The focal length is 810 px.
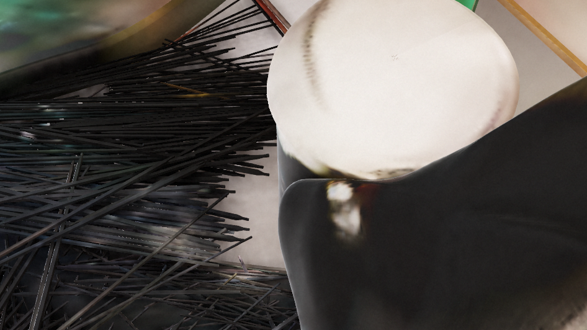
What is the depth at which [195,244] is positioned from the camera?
30.8cm

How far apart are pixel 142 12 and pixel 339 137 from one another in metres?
0.161

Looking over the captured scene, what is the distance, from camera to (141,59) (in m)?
0.384

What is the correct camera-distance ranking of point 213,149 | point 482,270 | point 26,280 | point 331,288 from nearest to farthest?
point 482,270, point 331,288, point 26,280, point 213,149

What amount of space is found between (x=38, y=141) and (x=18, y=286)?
0.204 ft

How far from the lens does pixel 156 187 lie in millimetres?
320

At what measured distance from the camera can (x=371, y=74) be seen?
0.277 meters

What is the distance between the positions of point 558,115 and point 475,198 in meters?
0.032

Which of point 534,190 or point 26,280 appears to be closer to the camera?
point 534,190

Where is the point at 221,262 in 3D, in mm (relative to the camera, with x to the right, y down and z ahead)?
(-30, 40, 336)

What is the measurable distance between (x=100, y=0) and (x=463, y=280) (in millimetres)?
241

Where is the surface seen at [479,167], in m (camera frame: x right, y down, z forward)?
(0.053, 0.001, 0.233)

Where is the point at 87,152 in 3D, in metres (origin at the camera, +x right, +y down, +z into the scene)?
(-0.085, -0.005, 0.335)

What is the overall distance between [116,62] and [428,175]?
0.190 metres

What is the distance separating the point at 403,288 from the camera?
249 mm

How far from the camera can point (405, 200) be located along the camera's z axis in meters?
0.247

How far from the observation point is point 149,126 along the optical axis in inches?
13.60

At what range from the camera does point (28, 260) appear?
0.301 m

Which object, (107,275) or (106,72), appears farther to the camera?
(106,72)

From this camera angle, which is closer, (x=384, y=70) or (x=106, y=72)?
(x=384, y=70)

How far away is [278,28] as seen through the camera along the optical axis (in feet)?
1.338

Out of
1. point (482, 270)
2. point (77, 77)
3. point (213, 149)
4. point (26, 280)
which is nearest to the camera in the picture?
point (482, 270)

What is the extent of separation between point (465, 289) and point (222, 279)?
12.0 cm
